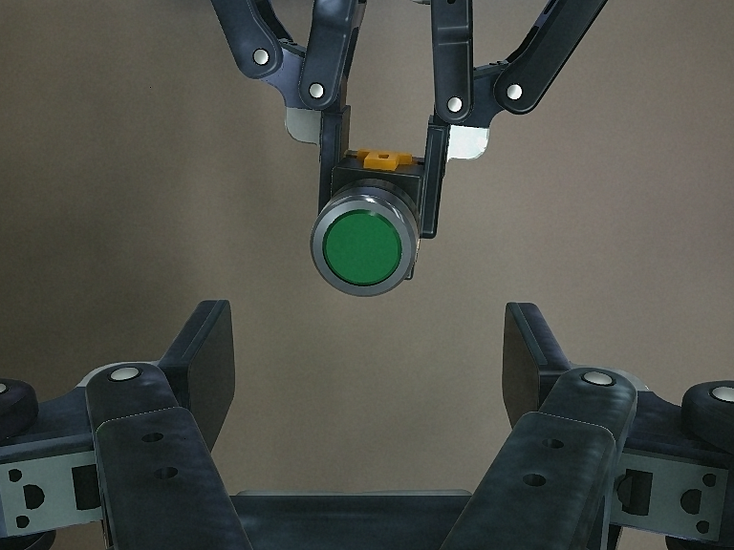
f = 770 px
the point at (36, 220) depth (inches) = 15.8
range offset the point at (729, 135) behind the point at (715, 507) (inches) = 12.3
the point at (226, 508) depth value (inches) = 3.1
